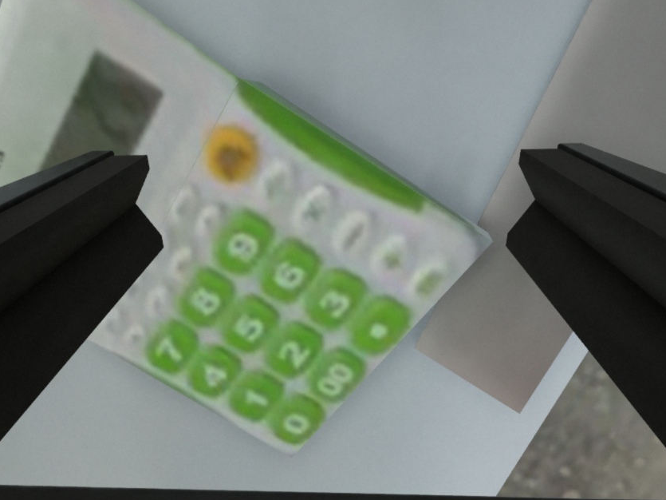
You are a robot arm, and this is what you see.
### Does the spot at 518,277 lie beyond 7 centimetres of the camera? Yes or no?
yes

### Does the spot at 258,204 lie beyond 30 centimetres of the camera? Yes or no?
no

### Does the spot at 257,156 lie beyond 20 centimetres of the camera? Yes or no?
no

### Does the spot at 59,294 lie beyond 4 centimetres of the camera? Yes or no?
yes

